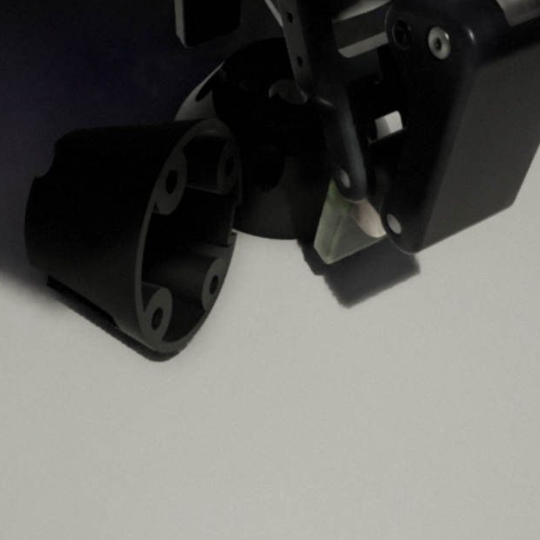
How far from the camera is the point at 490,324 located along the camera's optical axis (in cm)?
22.8

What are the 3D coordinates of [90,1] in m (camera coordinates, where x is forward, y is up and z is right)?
(0.279, 0.100, -0.067)

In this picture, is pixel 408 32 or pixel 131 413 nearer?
pixel 408 32

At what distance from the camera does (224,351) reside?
0.217 metres

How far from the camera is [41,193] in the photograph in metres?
0.186

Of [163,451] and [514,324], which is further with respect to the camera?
[514,324]

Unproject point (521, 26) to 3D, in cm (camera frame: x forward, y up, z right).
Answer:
(12.3, 3.8, 3.9)

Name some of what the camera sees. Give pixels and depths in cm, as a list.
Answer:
- black tapered cylinder (145, 202): 16.9 cm

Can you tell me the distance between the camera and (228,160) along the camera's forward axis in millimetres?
212

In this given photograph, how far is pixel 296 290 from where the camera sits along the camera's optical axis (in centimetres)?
22.8

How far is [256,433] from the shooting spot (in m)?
0.206

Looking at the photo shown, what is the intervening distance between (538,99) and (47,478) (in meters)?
0.148

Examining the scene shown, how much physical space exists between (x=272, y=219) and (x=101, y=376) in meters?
0.070

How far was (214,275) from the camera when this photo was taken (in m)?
0.218

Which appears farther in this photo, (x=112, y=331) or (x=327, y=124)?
(x=112, y=331)

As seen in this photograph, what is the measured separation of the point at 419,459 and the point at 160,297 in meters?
0.083

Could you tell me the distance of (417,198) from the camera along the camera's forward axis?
0.152 meters

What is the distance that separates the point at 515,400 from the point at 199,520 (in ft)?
0.309
